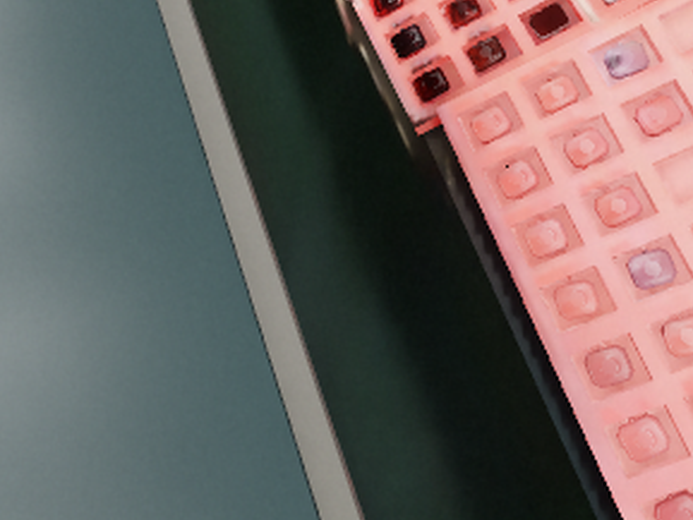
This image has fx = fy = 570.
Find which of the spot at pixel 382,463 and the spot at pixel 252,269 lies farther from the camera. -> The spot at pixel 382,463.
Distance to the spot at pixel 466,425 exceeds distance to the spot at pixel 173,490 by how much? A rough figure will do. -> 16in.
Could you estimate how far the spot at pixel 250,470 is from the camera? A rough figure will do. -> 10in.
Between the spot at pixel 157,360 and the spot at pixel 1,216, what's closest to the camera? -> The spot at pixel 157,360.
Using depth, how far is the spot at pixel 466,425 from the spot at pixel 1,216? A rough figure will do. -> 20in.
